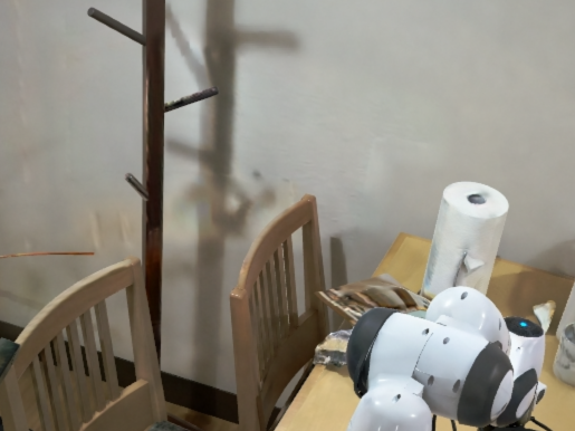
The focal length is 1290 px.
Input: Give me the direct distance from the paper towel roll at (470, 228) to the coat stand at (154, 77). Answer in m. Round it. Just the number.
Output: 0.8
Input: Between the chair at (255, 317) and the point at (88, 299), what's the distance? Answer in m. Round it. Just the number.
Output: 0.4
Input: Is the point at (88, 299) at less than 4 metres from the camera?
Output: yes
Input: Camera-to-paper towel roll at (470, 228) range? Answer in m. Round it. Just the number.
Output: 2.7
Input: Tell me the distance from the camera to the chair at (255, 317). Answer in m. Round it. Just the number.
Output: 2.9
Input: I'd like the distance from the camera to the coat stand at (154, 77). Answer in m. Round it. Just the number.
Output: 2.9
